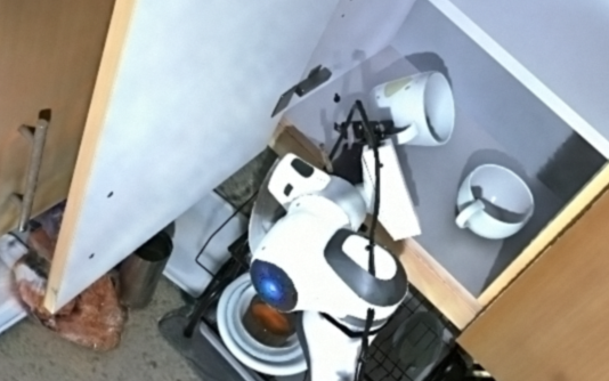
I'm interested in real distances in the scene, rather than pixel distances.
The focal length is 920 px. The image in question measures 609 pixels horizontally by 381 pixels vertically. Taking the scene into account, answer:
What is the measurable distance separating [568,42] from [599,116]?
0.380 feet

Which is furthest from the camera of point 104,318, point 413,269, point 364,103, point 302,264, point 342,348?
point 104,318

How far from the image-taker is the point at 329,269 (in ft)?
3.502

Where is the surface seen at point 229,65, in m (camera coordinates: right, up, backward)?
(-0.081, 0.136, -1.003)

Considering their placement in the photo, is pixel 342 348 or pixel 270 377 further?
pixel 270 377

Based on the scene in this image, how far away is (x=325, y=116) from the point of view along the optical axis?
1371mm

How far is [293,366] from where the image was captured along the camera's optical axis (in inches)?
68.38

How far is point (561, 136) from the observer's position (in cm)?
138.0

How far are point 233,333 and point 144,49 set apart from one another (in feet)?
3.320

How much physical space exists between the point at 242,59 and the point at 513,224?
48.4cm

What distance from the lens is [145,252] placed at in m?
1.784

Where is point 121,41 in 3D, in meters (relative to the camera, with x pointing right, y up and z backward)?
(-0.150, 0.123, -0.764)

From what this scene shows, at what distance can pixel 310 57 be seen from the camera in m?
1.258

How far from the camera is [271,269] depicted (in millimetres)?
1054

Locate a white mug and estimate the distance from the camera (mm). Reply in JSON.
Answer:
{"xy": [422, 102], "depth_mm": 1274}

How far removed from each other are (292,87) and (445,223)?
29.7 cm

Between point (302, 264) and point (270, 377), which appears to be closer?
point (302, 264)

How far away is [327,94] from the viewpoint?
4.592 ft
